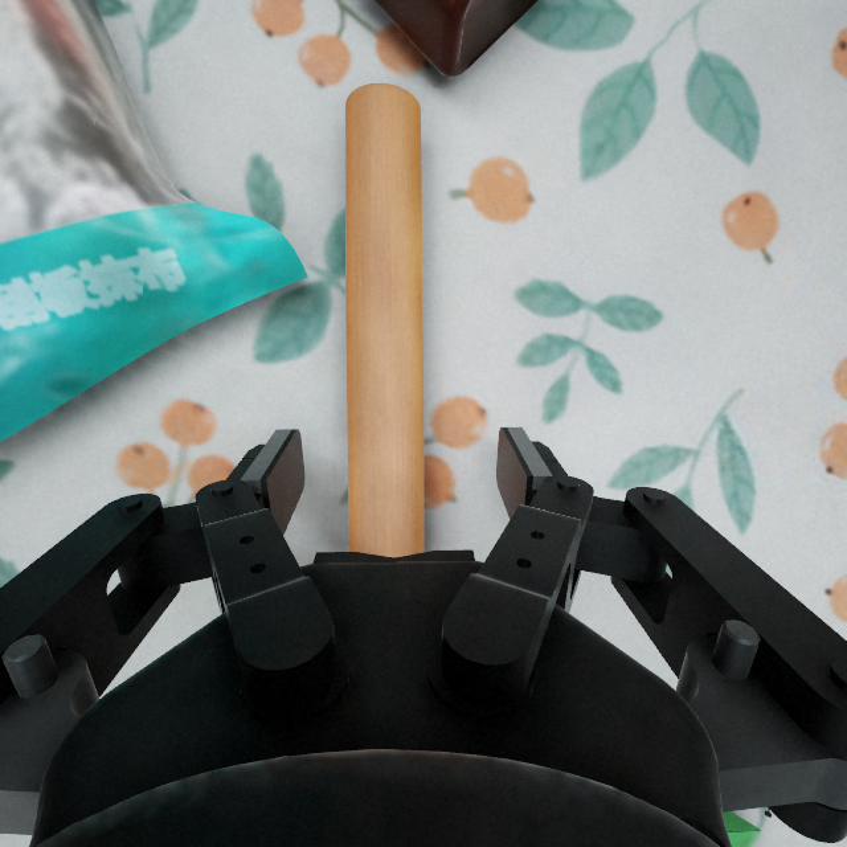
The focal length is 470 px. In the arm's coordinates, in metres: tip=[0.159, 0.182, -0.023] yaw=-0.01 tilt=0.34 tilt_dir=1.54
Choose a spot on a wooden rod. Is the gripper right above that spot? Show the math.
Wooden rod: at (395, 242)
Going straight down, the gripper lands at: (401, 448)
Gap right in the image ≈ -0.002 m
Gap up in the image ≈ 0.070 m
Image right, in the arm's axes = (cos(yaw), sin(yaw)) = (cos(-0.01), sin(-0.01)) = (1.000, -0.010)
Image up, in the arm's axes = (-sin(yaw), cos(yaw)) = (0.010, 1.000)
Move = gap right × image right + gap up × image up = -0.002 × (1.000, -0.010) + 0.070 × (0.010, 1.000) = (-0.001, 0.070) m
New position = tip + move = (0.159, 0.182) + (-0.001, 0.070) = (0.158, 0.252) m
Length of the move = √((-0.001)² + 0.070²) = 0.070 m
Lined up (within 0.02 m)? 0.070 ≥ 0.02, so no
